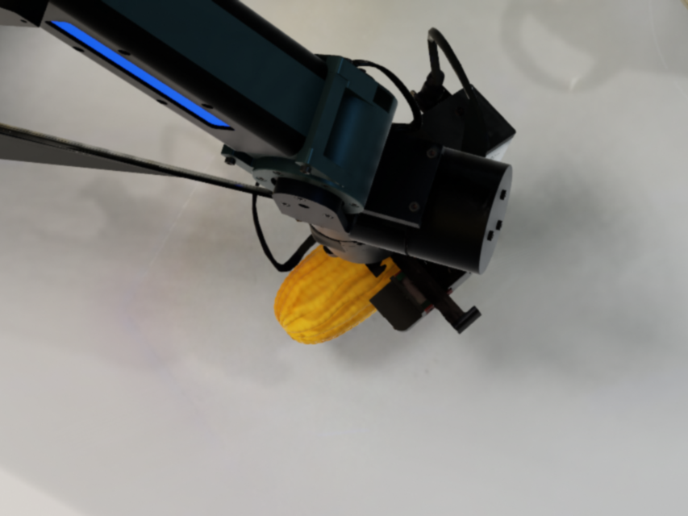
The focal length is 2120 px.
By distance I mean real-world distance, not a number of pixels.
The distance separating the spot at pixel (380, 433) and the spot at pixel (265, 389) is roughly 0.08 m.
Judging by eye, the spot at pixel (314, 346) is 1.38 m from the camera.
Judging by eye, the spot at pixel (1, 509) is 1.37 m from the camera.
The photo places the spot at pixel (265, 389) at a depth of 1.38 m.
